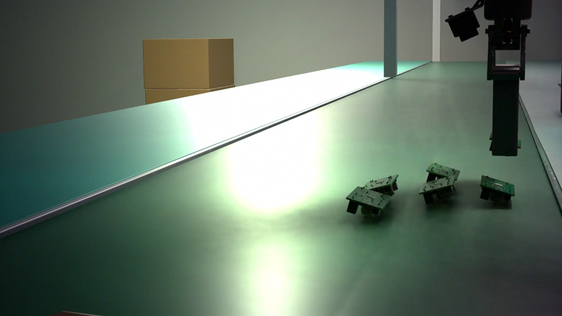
1. Can you tell how far the green circuit board at pixel (359, 195) is from the camera, in centimetres? Spell it out.
Seventy-six centimetres
2. What distance separates the surface at (118, 276) from the green circuit board at pixel (359, 195), in centimetres? Spell it out.
Twenty-four centimetres
3. the depth at the surface at (210, 119), in centimetres? Spell it out.
One hundred sixty-three centimetres
4. Report the depth value at the surface at (95, 135). Measure in centimetres. Spell it out.
One hundred thirty-eight centimetres
